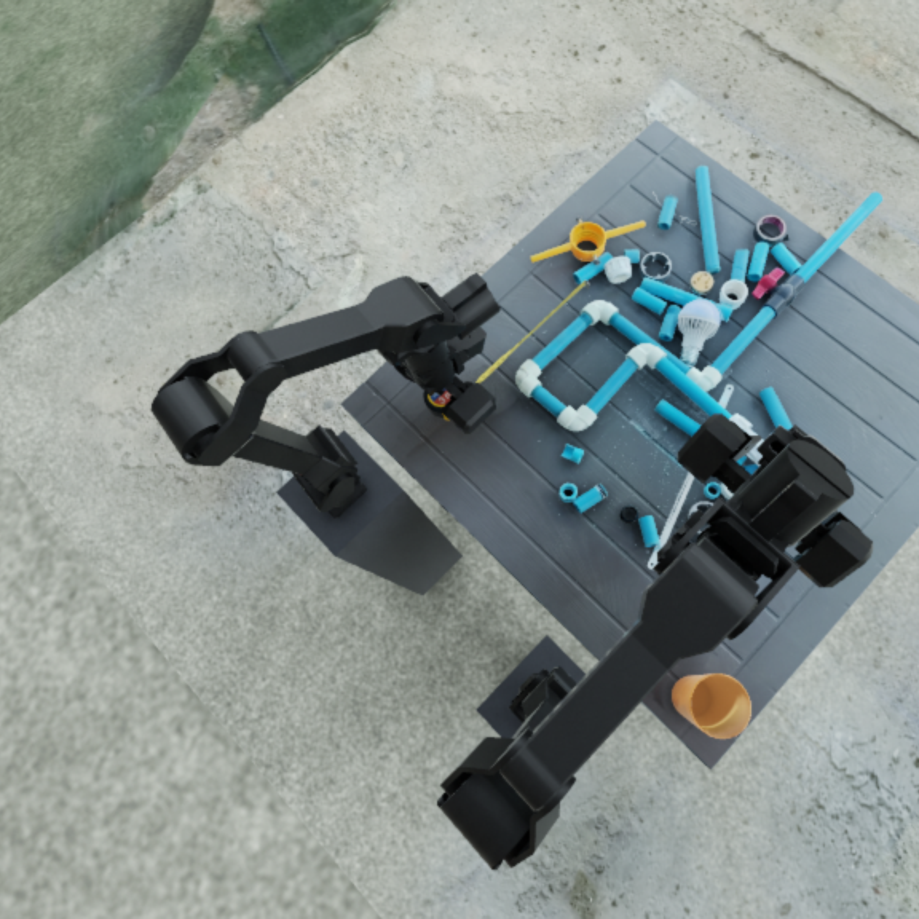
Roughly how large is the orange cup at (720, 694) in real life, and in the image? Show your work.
True size ≈ 7.3 cm
Opposite edges: (692, 723), (736, 679)
Size in pixels = √((736 - 692)² + (723 - 679)²) = 62 px
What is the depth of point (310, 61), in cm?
220.6
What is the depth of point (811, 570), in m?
0.602
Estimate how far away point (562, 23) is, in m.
2.121
